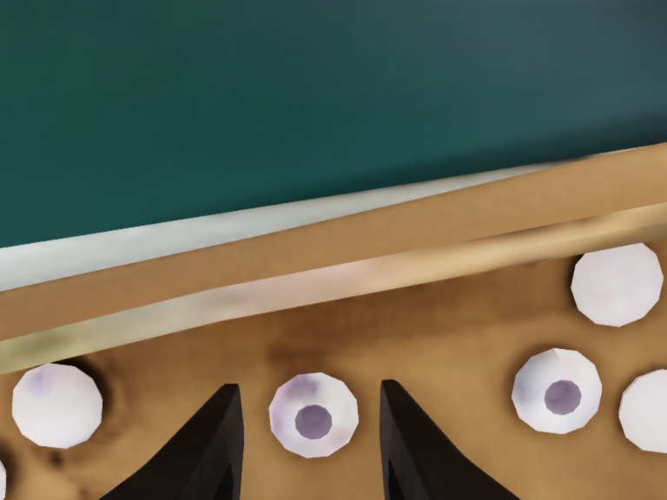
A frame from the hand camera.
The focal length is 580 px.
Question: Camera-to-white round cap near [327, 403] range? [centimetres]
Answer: I'd estimate 12.0 cm.

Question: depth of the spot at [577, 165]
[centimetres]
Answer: About 12.5 cm from the camera.

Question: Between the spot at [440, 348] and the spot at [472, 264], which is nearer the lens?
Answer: The spot at [472, 264] is in front.

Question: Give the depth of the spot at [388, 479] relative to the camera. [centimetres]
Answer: 10.2 cm, roughly.

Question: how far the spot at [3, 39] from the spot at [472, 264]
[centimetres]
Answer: About 11.4 cm apart.

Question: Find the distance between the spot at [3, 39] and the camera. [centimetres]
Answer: Roughly 12.6 cm from the viewpoint.

